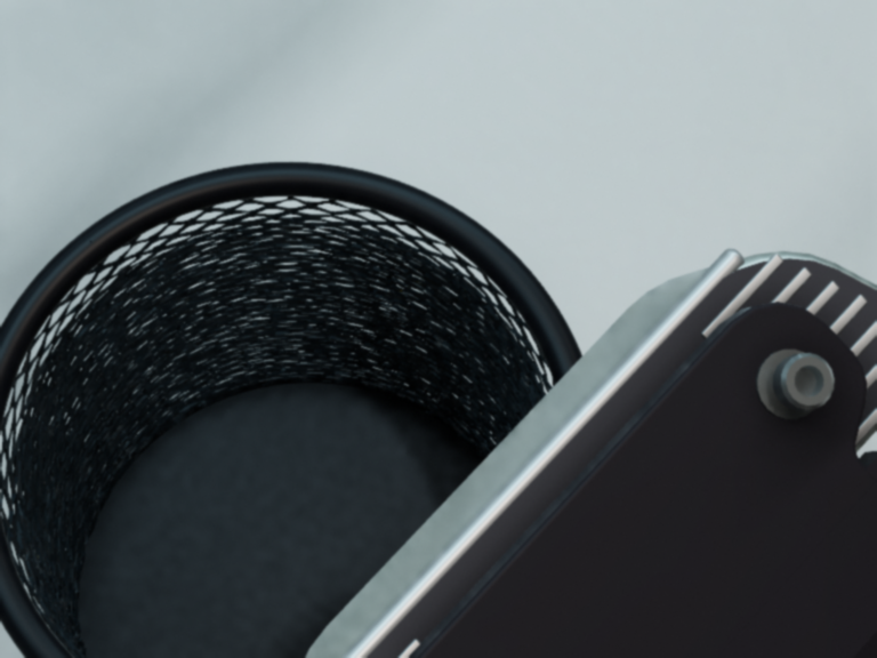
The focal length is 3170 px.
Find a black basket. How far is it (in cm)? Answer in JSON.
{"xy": [243, 490], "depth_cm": 55.1}
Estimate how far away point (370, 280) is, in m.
0.498
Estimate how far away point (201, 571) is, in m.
0.547
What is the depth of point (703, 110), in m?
0.574
